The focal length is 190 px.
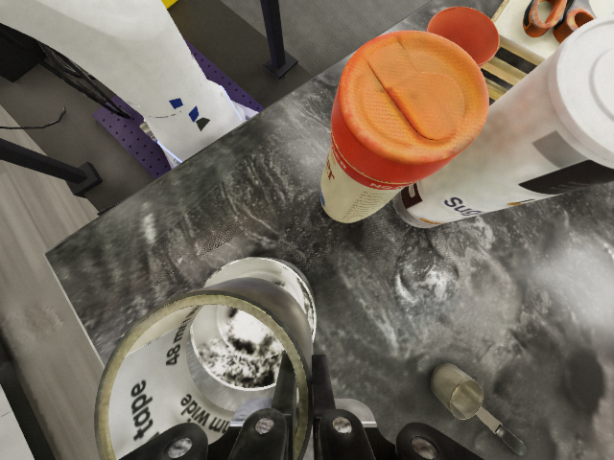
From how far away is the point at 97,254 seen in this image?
0.820 ft

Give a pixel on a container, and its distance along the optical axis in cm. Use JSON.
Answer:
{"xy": [398, 144], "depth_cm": 8.8}

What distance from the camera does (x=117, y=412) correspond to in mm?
79

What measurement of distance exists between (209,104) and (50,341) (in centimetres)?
182.9

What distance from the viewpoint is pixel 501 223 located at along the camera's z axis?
253 millimetres

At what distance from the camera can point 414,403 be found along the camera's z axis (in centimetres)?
22.3

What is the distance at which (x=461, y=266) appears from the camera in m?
0.246

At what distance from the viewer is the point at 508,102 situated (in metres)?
0.111

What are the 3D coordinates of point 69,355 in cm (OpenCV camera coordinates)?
(-139.8, 73.7, 113.1)

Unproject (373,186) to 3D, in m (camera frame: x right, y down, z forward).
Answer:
(0.041, -0.027, 0.119)

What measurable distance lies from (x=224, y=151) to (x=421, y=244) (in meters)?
0.295

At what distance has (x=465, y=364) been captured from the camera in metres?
0.229

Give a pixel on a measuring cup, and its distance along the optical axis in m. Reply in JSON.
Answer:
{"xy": [462, 399], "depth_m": 0.212}

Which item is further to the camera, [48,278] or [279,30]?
[48,278]

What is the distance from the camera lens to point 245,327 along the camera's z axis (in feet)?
0.665

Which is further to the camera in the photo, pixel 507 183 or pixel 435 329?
pixel 435 329

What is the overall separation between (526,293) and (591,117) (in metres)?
0.250

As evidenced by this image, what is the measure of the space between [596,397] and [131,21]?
24.96 inches
